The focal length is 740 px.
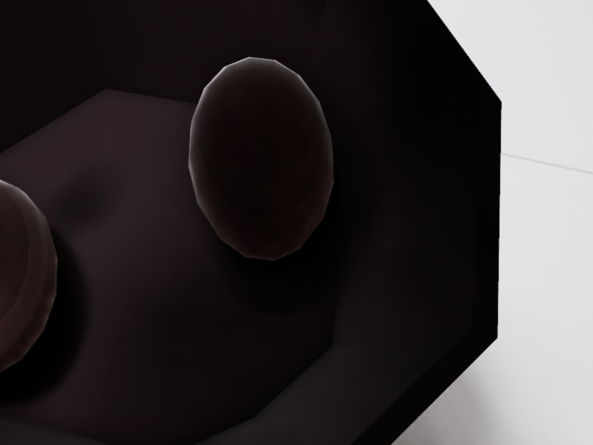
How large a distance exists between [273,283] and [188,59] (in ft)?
0.282

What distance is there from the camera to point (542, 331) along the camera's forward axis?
407 millimetres

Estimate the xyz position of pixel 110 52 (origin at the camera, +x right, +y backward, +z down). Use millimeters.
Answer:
(-67, -265, -61)

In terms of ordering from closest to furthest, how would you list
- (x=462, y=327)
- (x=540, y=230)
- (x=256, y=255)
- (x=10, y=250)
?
(x=462, y=327) → (x=10, y=250) → (x=256, y=255) → (x=540, y=230)

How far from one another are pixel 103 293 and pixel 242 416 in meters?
0.061

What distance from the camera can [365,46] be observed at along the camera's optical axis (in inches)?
9.18

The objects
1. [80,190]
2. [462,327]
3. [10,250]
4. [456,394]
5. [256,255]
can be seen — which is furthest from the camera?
[456,394]

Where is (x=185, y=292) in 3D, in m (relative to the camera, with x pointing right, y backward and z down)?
(-0.037, -0.243, 0.023)

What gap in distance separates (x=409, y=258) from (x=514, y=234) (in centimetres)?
23.9

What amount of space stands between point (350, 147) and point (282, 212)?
0.139ft

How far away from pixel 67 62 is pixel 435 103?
0.133 meters

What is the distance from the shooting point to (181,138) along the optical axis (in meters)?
0.267

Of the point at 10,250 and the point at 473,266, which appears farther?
the point at 10,250

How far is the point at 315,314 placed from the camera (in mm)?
242

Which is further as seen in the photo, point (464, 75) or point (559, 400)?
point (559, 400)

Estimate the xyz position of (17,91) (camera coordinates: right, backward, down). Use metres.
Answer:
(-0.097, -0.255, -0.046)

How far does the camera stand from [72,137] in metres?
0.265

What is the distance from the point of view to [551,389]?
0.394 meters

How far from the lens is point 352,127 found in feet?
0.801

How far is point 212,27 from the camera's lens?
25.4 cm

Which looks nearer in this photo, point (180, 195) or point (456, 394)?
point (180, 195)

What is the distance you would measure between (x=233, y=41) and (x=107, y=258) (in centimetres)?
8.6

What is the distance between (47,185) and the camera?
257mm
